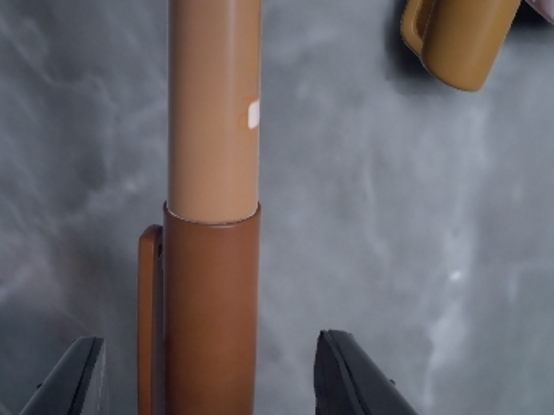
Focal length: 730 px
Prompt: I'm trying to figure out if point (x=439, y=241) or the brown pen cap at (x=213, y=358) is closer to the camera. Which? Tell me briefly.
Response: Going with the brown pen cap at (x=213, y=358).

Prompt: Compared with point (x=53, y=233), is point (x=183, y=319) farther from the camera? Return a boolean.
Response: false

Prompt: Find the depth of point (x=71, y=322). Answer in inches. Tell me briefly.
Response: Estimated at 6.0 inches.

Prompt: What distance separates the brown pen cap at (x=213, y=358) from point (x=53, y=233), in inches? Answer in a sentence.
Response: They're about 2.3 inches apart.

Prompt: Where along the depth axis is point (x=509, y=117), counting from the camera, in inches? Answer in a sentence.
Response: It's roughly 5.7 inches from the lens.

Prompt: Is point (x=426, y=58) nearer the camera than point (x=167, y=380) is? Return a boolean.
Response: false

